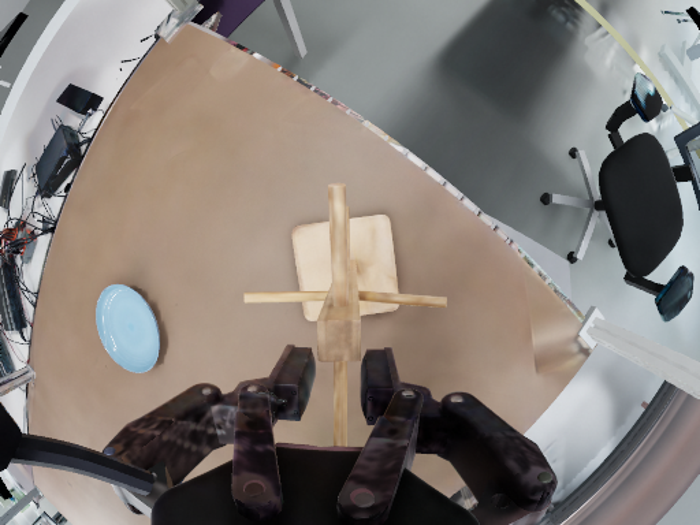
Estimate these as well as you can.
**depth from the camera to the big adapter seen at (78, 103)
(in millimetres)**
approx. 454 mm

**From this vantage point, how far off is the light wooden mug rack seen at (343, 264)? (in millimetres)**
approx. 181 mm

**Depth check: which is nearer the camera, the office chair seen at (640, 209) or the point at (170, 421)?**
the point at (170, 421)

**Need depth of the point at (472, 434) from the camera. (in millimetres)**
approx. 85 mm

